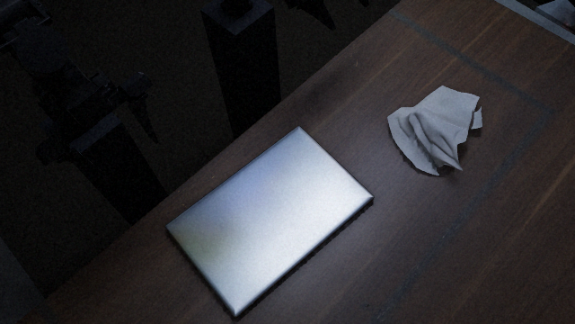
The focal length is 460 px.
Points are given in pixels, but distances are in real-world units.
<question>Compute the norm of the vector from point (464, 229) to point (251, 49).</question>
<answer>roughly 72.9 cm</answer>
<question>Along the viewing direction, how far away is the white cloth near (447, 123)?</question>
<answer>roughly 95.0 cm</answer>
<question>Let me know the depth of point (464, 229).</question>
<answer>roughly 91.0 cm</answer>
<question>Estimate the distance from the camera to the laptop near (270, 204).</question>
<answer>roughly 93.1 cm</answer>
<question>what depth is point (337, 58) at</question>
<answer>roughly 113.2 cm</answer>
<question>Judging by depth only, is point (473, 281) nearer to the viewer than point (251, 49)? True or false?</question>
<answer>true</answer>
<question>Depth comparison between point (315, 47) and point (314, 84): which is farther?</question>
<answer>point (315, 47)</answer>
